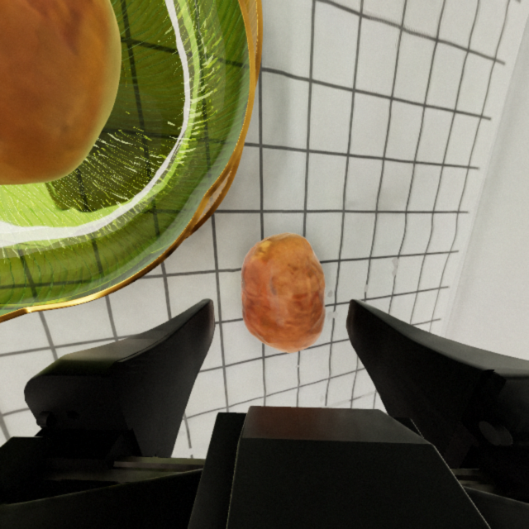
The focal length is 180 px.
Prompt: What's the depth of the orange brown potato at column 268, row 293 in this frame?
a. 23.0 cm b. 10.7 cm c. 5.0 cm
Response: b.

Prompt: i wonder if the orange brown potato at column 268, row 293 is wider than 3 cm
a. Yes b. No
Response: a.

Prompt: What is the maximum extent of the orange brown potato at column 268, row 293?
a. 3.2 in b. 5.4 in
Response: a.

